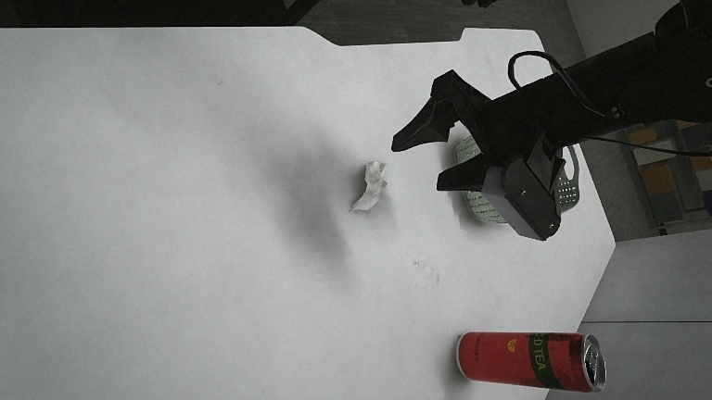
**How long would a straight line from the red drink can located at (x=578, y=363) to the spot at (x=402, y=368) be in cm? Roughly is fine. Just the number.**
17

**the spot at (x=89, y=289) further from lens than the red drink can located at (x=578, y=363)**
No

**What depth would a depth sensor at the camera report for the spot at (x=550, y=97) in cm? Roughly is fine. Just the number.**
29

